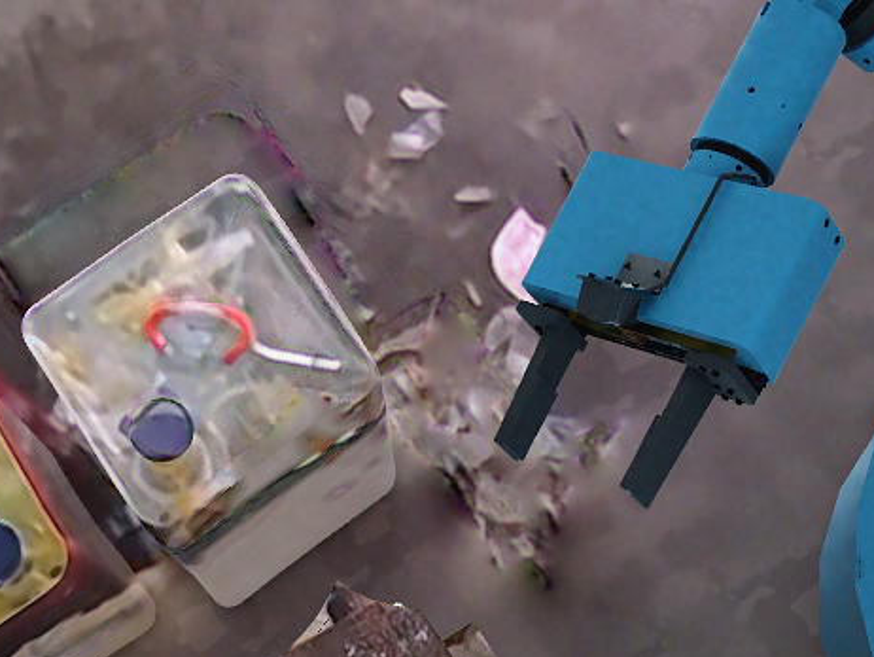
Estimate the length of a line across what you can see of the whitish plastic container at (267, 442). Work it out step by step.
Actual span ≈ 24.3 cm
Opposite edges: (108, 471), (344, 314)
Apparent span = sqrt((344 - 108)^2 + (471 - 314)^2) = 283 px
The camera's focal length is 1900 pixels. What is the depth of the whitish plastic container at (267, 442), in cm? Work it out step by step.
Distance from the camera = focal length * actual span / apparent span = 1900 * 24.3 / 283 = 163.1 cm
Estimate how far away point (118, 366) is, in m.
1.626
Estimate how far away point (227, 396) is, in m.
1.611
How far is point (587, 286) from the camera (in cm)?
94.0
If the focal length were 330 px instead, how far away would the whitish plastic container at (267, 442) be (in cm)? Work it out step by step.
Distance from the camera = focal length * actual span / apparent span = 330 * 24.3 / 283 = 28.3 cm
